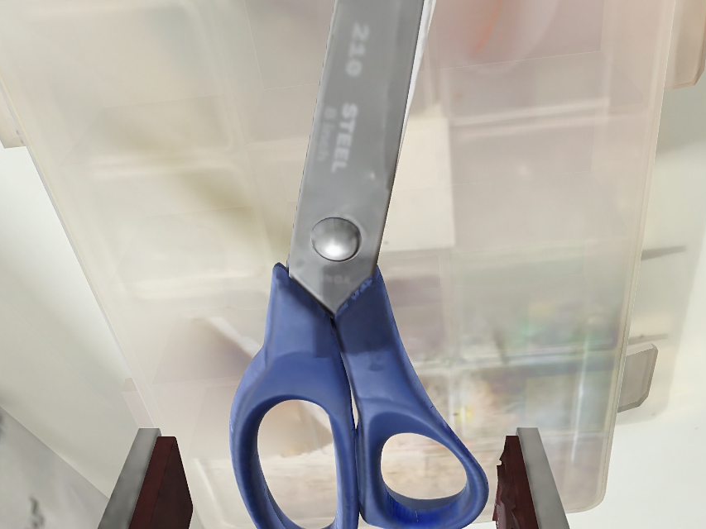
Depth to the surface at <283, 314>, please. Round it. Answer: 15 centimetres.
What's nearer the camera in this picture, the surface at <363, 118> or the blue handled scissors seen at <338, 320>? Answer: The surface at <363, 118>.
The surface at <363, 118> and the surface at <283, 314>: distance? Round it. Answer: 5 centimetres.
